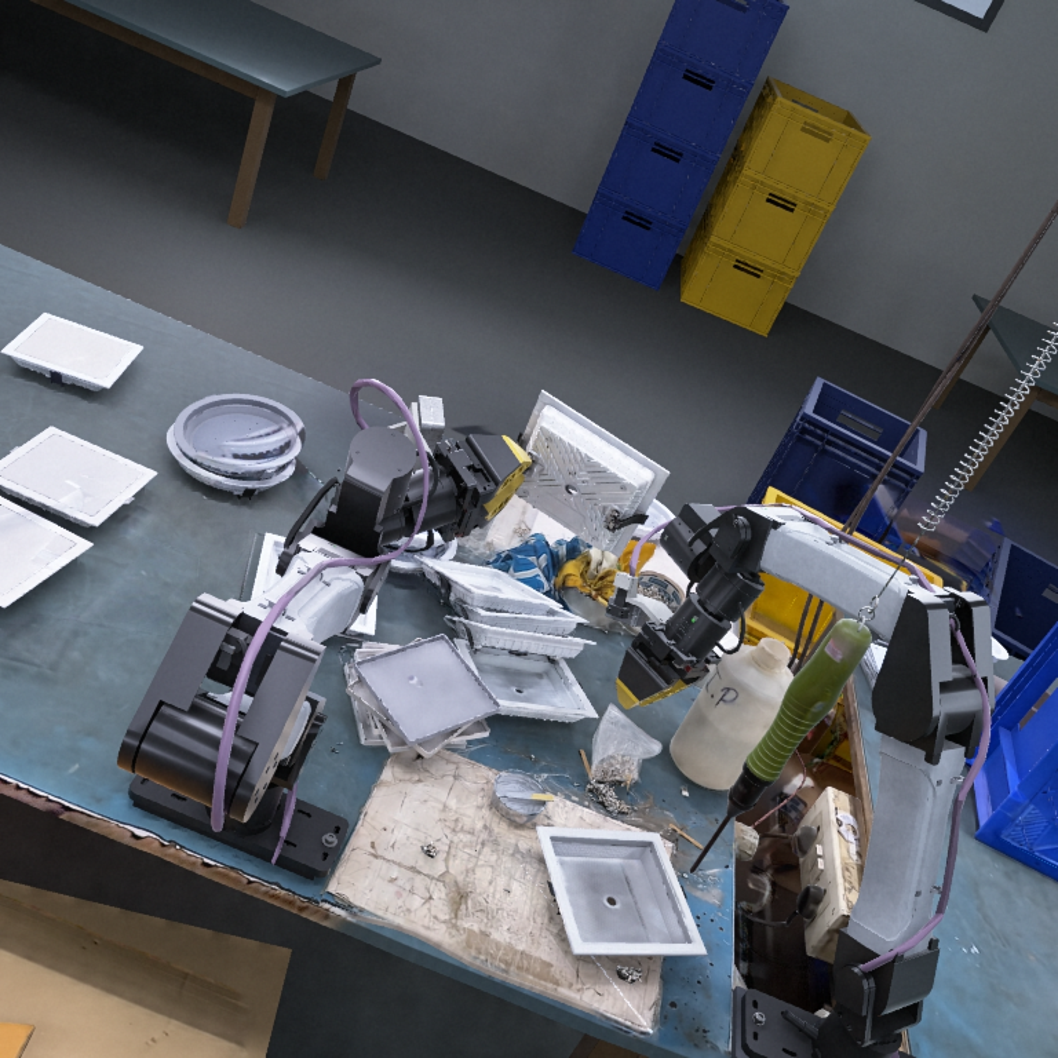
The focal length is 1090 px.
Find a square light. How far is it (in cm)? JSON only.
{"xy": [554, 456], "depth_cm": 106.8}
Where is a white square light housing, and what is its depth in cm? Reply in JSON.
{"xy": [608, 865], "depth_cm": 113.4}
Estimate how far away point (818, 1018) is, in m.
1.074
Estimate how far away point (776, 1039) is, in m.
1.035
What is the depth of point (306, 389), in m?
1.771
